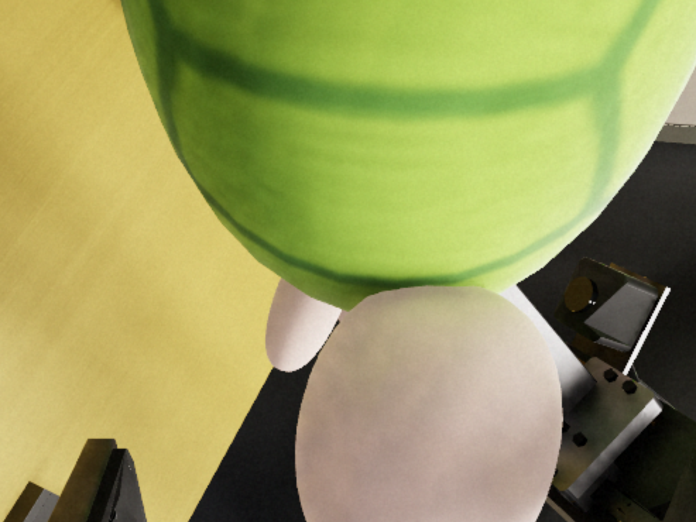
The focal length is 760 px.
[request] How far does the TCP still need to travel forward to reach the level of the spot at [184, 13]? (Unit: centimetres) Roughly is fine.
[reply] Looks like 2 centimetres.
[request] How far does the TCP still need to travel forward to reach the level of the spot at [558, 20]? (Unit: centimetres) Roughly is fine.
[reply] Looks like 1 centimetre.
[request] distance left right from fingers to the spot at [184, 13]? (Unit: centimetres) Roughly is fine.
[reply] Around 3 centimetres left.
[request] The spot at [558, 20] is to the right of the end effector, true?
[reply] Yes.
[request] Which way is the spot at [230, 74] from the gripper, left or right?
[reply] I'm going with left.
